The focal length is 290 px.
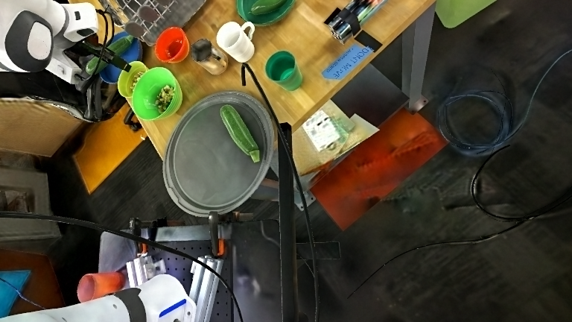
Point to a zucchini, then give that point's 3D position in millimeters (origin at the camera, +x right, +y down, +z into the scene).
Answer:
(240, 133), at (-112, -69, 723)

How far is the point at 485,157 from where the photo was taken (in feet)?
3.982

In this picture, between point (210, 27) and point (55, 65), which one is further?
point (210, 27)

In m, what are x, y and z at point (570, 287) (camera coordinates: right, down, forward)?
(1.026, 0.456, 1.050)

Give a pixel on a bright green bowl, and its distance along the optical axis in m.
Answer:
[161, 77], 0.863 m

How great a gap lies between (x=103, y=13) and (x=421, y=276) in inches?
55.41

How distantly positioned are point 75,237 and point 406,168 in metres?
2.177

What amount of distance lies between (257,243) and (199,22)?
2.240 feet

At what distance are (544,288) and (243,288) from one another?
1135mm

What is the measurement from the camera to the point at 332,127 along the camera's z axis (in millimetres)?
1204

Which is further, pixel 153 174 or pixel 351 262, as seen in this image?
pixel 153 174

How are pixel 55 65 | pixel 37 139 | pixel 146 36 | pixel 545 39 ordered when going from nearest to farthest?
pixel 55 65 < pixel 146 36 < pixel 545 39 < pixel 37 139

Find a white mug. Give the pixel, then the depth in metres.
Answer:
(243,51), 0.765 metres

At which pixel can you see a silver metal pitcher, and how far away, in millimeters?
[214, 57], 748 millimeters

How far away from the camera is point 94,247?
1930 mm

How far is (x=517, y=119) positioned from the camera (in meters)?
1.196

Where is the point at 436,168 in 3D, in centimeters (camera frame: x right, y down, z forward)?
(66.0, 3.4, 127.2)

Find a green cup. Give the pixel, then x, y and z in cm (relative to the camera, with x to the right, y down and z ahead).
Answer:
(281,74), at (-1.2, -21.9, 74.0)

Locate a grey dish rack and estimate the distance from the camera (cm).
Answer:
(149, 16), 83.1 cm

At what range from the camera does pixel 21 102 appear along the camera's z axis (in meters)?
1.829

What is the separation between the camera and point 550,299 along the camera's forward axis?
106.4cm

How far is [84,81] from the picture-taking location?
3.958ft

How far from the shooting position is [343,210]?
1386 mm
